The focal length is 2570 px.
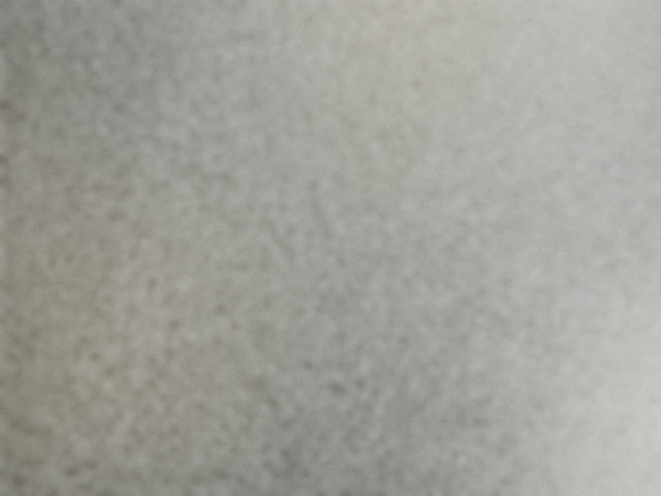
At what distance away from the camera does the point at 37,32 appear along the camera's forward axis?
86.8cm

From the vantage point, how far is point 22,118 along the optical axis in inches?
34.92

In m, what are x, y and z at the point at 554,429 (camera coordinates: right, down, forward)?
(0.078, 0.064, 0.900)

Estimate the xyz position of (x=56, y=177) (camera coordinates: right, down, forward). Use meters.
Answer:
(-0.096, -0.025, 0.896)

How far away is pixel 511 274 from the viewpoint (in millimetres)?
872

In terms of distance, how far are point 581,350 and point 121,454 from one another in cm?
18.3

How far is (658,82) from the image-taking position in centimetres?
82.3

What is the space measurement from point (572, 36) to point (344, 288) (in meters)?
0.129

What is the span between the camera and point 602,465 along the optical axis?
35.56 inches

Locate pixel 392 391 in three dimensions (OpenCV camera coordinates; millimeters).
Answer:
(22, 51, 908)

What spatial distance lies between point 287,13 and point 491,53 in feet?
0.224

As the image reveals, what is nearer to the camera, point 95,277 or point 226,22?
point 226,22

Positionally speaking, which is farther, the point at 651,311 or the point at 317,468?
the point at 317,468

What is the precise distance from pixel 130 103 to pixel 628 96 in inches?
6.70

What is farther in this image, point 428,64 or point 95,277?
point 95,277

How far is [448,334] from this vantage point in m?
0.891

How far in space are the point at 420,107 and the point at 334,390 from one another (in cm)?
12.0

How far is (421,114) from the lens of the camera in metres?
0.849

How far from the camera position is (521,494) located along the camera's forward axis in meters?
0.918

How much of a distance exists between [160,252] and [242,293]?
0.032 meters

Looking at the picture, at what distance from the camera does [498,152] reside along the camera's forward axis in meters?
0.850
